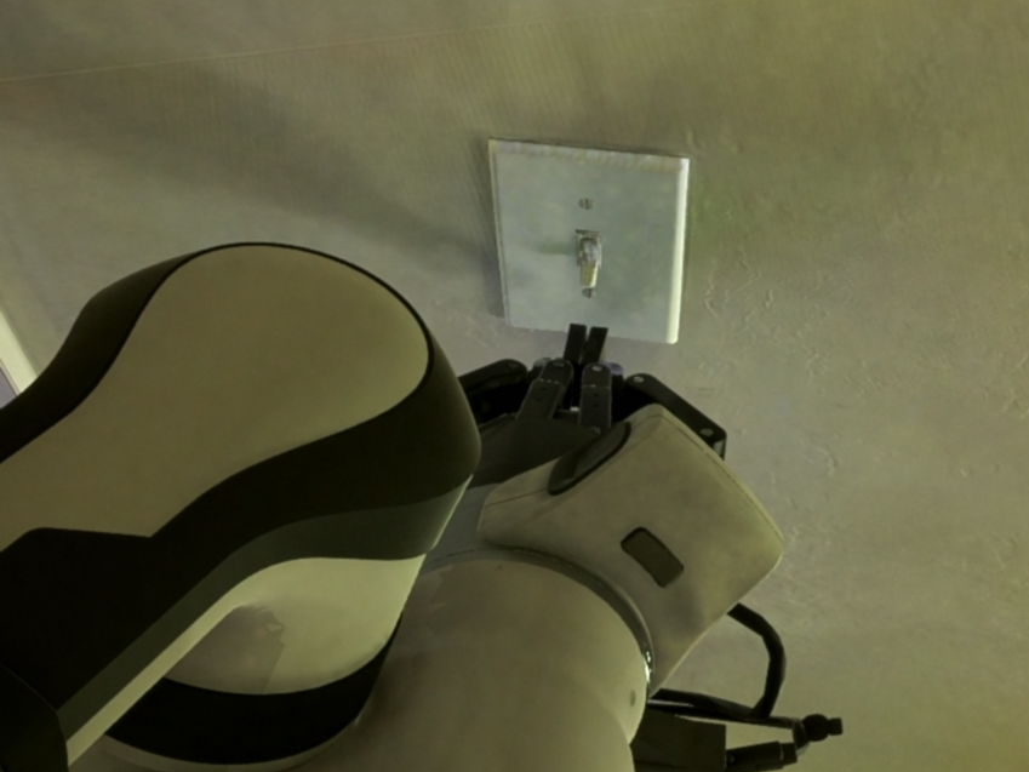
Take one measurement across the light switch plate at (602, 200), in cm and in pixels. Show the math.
Actual size ≈ 7.9 cm
Edges: (495, 233), (682, 251)
Apparent size = sqrt((682 - 495)^2 + (251 - 233)^2) = 188 px
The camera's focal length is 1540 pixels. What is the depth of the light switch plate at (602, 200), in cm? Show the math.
Distance = focal length * actual size / apparent size = 1540 * 7.9 / 188 = 64.7 cm
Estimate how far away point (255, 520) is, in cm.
31.9
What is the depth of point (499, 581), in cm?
45.0
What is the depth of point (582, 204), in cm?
63.0
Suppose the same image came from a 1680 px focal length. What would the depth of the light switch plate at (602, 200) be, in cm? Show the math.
Distance = focal length * actual size / apparent size = 1680 * 7.9 / 188 = 70.6 cm
